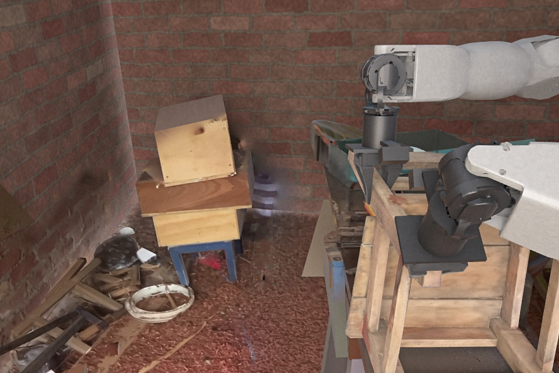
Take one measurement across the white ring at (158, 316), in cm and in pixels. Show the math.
Actual span ~ 28.5 cm
Opposite edges: (131, 307), (194, 298)
Span in pixels = sqrt((194 - 131)**2 + (307 - 298)**2) = 64 px
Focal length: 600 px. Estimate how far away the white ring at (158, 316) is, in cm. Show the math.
Depth = focal length * actual span / span in pixels = 600 * 28.5 / 64 = 267.2 cm
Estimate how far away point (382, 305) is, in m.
1.07
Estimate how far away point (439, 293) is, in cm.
106.8
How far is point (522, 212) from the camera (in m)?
0.59
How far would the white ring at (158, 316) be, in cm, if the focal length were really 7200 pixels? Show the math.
Depth = focal length * actual span / span in pixels = 7200 * 28.5 / 64 = 3206.2 cm
